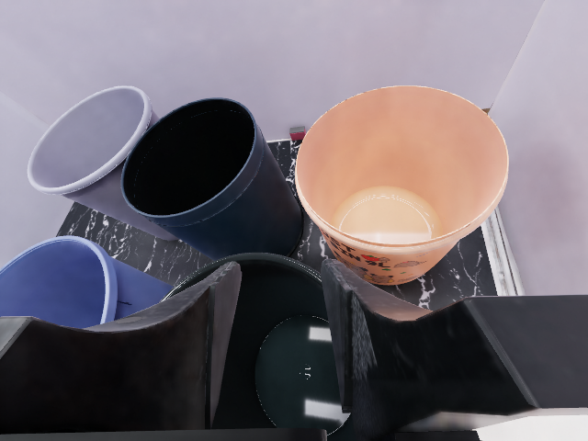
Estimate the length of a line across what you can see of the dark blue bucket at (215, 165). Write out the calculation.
Real size ≈ 19.6 cm
Edges: (155, 224), (275, 159)
Apparent size = √((275 − 155)² + (224 − 159)²) = 136 px
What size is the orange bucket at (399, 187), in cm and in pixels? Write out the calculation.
Real size ≈ 24.5 cm
Edges: (324, 237), (475, 105)
Apparent size = √((475 − 324)² + (237 − 105)²) = 201 px
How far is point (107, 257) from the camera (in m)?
0.333
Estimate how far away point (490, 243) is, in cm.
47.7
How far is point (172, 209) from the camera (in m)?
0.497
